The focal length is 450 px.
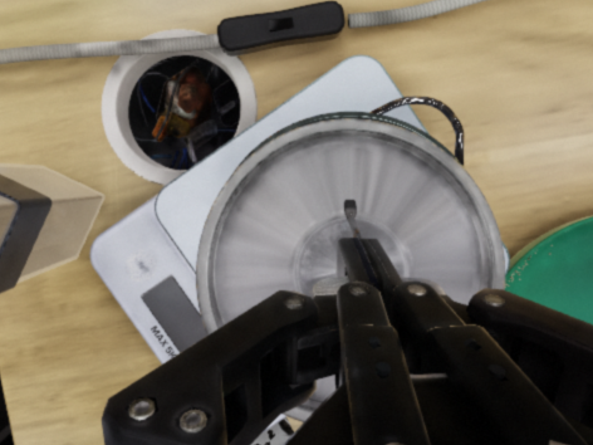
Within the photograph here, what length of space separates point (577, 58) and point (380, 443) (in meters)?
0.29

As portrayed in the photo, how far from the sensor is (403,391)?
0.08 m

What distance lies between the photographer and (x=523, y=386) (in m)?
0.09

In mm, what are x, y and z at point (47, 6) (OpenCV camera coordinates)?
(-150, -130, 255)

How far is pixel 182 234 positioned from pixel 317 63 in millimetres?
128

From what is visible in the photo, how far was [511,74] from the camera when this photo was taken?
274 millimetres

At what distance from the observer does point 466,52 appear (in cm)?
27.1

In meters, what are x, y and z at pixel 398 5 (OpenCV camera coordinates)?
(0.061, -0.129, 0.266)

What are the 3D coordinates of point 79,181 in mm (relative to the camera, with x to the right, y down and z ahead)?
(-133, -25, 267)

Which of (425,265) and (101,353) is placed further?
(101,353)

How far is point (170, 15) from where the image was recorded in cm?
26.0

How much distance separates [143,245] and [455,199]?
16.8 centimetres

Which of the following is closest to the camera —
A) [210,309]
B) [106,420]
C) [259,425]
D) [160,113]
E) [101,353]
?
[106,420]

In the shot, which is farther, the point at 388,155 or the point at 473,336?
the point at 388,155

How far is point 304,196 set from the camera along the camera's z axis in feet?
0.59

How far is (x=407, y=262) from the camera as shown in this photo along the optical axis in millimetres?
179

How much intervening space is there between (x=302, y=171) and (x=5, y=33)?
0.21 meters

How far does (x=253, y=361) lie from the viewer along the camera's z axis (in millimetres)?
103

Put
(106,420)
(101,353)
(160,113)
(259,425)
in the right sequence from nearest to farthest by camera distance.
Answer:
1. (106,420)
2. (259,425)
3. (101,353)
4. (160,113)

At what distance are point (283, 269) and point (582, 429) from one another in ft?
0.35

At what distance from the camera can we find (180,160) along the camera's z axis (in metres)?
1.04

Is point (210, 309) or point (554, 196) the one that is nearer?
point (210, 309)

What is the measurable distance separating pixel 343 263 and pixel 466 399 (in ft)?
0.23
